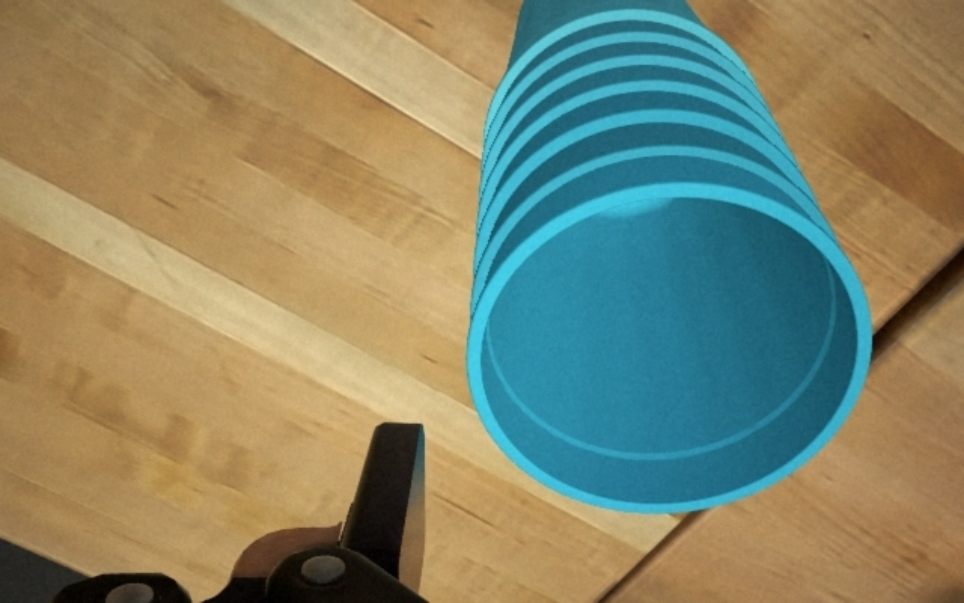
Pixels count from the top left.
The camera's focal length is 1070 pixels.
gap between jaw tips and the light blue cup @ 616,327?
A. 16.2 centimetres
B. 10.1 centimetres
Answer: B. 10.1 centimetres
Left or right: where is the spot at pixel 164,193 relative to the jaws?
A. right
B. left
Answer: B. left
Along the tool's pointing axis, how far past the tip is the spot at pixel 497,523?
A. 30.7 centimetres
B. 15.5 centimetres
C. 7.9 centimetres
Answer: A. 30.7 centimetres
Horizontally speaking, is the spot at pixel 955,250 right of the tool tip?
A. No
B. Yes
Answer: B. Yes
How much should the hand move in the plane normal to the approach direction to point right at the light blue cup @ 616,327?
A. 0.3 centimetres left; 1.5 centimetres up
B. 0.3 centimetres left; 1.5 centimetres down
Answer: B. 0.3 centimetres left; 1.5 centimetres down
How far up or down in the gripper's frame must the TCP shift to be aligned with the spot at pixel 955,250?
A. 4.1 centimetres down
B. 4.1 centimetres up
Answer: A. 4.1 centimetres down
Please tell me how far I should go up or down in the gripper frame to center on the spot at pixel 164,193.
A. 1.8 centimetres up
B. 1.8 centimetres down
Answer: B. 1.8 centimetres down
